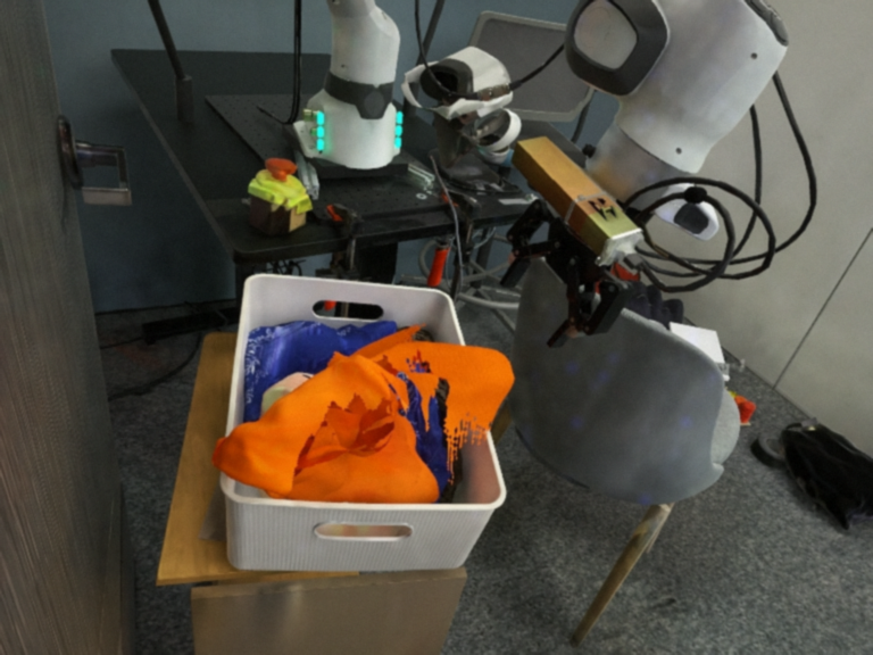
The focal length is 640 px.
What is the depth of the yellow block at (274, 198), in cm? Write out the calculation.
Real size ≈ 10.0 cm
Opposite edges: (262, 170), (288, 231)
Apparent size = √((288 - 262)² + (231 - 170)²) = 66 px
Distance from the camera = focal length · real size / apparent size = 640 · 10.0 / 66 = 97.0 cm
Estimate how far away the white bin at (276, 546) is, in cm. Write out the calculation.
Real size ≈ 29.5 cm
Opposite edges: (227, 543), (504, 484)
Apparent size = √((504 - 227)² + (543 - 484)²) = 283 px
Distance from the camera = focal length · real size / apparent size = 640 · 29.5 / 283 = 66.7 cm
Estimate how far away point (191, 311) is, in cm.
216.3
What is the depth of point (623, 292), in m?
0.601
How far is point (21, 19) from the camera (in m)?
0.629
